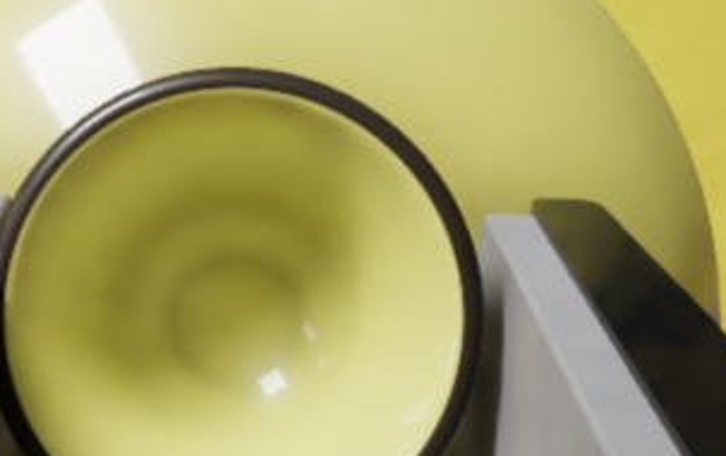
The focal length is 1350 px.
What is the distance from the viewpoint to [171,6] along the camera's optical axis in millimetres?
95

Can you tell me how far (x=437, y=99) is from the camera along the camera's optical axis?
95mm

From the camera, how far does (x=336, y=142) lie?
7.7 centimetres

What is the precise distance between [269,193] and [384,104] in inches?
0.59

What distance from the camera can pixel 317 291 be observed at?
0.278ft

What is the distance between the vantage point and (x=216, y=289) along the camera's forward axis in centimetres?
8.6

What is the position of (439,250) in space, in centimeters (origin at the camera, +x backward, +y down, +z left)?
(-7.7, 0.1, -0.4)

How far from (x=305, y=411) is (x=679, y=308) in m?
0.024

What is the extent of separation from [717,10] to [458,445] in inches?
16.66

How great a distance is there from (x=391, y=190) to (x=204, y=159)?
0.011 m

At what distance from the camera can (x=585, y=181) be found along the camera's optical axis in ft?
0.322

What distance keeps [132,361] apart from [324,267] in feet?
0.043

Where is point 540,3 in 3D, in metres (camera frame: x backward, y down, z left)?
(-0.103, -0.016, -0.013)

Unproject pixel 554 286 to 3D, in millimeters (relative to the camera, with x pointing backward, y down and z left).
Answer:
(-74, 3, -10)

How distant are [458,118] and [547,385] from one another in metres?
0.033

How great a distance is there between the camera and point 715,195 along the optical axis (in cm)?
41.4

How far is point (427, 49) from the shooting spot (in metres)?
0.096

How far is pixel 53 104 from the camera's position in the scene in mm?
92
